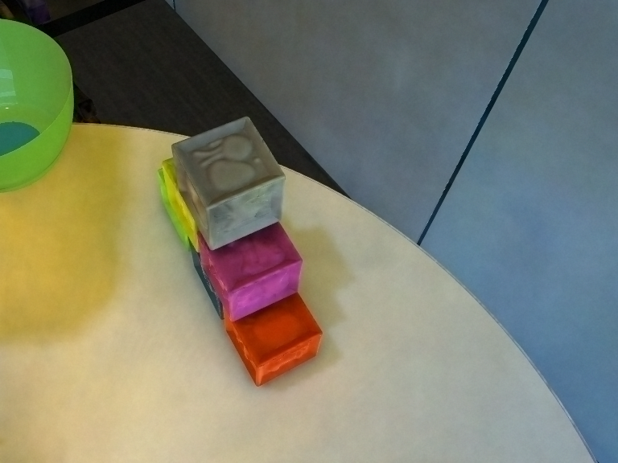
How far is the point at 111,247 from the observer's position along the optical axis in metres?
0.520

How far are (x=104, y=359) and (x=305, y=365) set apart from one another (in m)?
0.156

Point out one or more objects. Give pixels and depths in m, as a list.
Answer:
- grey brown block [231, 178]: 0.374 m
- magenta block [271, 276]: 0.411 m
- red orange block [278, 345]: 0.437 m

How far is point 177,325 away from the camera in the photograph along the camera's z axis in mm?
492

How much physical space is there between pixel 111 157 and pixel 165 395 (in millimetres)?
230

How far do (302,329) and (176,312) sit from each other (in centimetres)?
11.5

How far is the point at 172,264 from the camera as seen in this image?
518 millimetres

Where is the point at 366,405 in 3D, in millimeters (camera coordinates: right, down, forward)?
(44, 135, 473)

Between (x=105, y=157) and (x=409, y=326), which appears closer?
(x=409, y=326)

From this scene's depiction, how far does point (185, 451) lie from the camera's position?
44.6cm

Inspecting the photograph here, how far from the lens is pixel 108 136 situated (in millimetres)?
576

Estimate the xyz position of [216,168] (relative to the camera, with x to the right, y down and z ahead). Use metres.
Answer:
(-0.057, -0.039, 0.377)

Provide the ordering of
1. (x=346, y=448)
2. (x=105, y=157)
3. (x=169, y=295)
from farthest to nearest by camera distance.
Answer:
(x=105, y=157)
(x=169, y=295)
(x=346, y=448)

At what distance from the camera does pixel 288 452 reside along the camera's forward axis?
45.1 cm

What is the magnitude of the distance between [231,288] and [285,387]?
0.120 meters

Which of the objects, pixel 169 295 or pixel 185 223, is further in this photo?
pixel 169 295

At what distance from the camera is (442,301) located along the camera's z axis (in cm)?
52.2

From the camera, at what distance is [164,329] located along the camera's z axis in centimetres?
48.9
